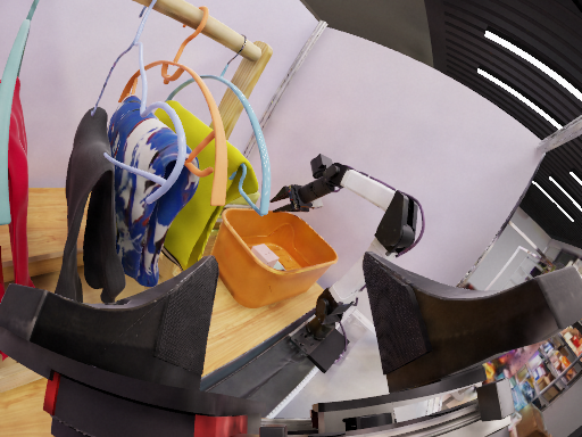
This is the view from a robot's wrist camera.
the light blue hanger at pixel x=265, y=173 or the wooden clothes rack at pixel x=257, y=62 in front ... the light blue hanger
est. distance the wooden clothes rack at pixel x=257, y=62 to the dark grey trousers at pixel x=82, y=175 ... 0.321 meters
Euclidean distance the orange hanger at pixel x=215, y=200 to the light blue hanger at pixel x=265, y=173 ... 0.079 meters
the dark grey trousers at pixel x=82, y=175 distance from viewpoint ... 0.217 meters
the orange hanger at pixel x=215, y=200 z distance from camera ... 0.224 meters
estimated depth of the surface at x=196, y=13 ... 0.242 meters
3D dist the surface at x=179, y=301 to the surface at x=179, y=365 ... 0.027 meters
